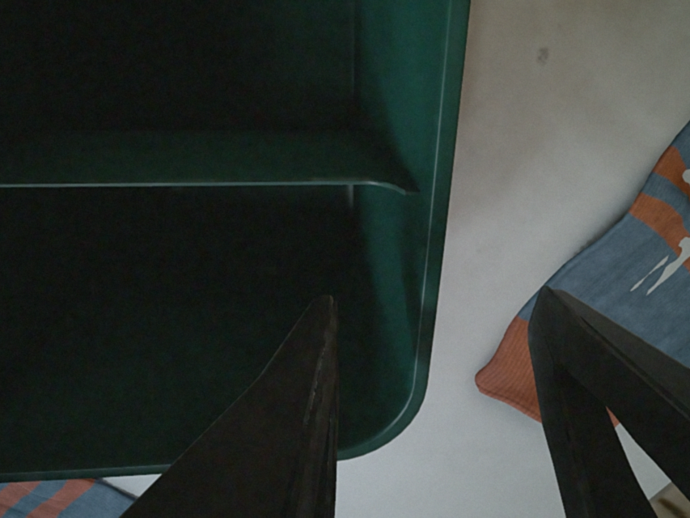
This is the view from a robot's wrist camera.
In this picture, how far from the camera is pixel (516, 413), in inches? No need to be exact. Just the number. 9
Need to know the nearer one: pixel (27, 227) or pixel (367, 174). pixel (367, 174)
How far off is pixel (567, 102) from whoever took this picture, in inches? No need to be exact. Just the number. 7
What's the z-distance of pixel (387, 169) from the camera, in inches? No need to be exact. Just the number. 4
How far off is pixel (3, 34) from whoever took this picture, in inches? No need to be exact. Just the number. 6
